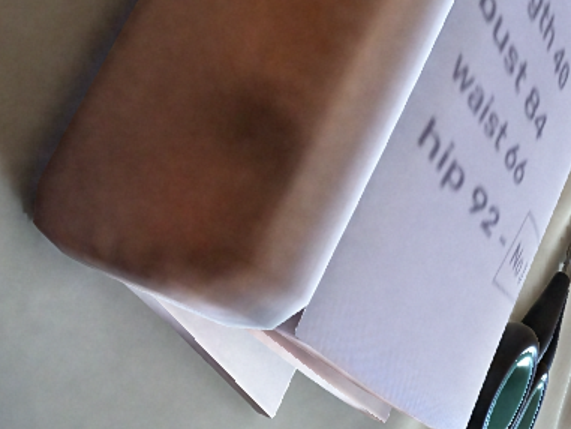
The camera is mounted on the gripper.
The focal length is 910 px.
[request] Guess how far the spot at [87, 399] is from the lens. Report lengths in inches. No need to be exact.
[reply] About 5 in from the camera.
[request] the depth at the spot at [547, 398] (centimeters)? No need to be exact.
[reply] Around 43 cm.
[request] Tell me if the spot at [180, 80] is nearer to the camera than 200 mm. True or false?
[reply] True
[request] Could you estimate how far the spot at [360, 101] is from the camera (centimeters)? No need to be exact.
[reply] About 10 cm from the camera.
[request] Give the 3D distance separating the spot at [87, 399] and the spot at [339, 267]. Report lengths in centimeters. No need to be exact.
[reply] roughly 4 cm
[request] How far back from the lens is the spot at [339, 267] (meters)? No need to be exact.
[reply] It's 0.13 m away.
